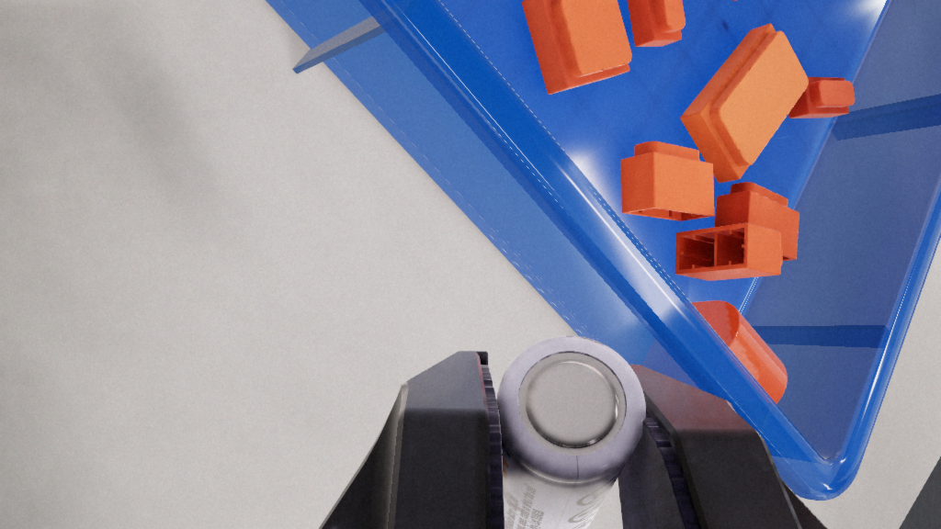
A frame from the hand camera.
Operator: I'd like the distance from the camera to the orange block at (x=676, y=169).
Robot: 31.6 cm
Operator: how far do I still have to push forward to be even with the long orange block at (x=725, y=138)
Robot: 23.6 cm
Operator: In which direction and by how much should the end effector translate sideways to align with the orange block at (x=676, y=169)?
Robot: Right 6.3 cm
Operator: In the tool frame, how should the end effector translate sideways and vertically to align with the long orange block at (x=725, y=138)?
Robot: Right 8.6 cm / down 3.9 cm
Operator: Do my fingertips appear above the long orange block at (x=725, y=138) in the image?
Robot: No
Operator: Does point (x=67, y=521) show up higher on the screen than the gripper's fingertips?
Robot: No
